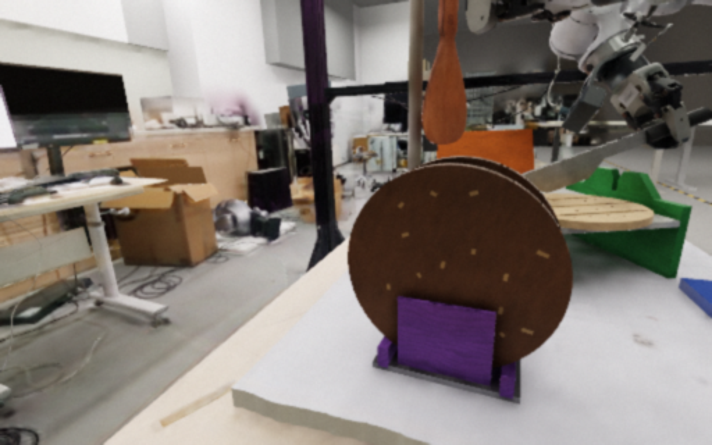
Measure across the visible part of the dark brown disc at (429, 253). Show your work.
True size: about 16.7 cm
Opposite edges: (350, 235), (572, 287)
Apparent size = sqrt((572 - 350)^2 + (287 - 235)^2) = 228 px
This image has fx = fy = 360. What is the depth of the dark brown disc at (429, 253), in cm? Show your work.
Depth = focal length * true size / apparent size = 360 * 16.7 / 228 = 26.4 cm
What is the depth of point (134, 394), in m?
1.21
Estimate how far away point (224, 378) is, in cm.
34.4
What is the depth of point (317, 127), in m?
1.69
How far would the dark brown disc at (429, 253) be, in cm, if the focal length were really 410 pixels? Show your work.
Depth = focal length * true size / apparent size = 410 * 16.7 / 228 = 30.0 cm
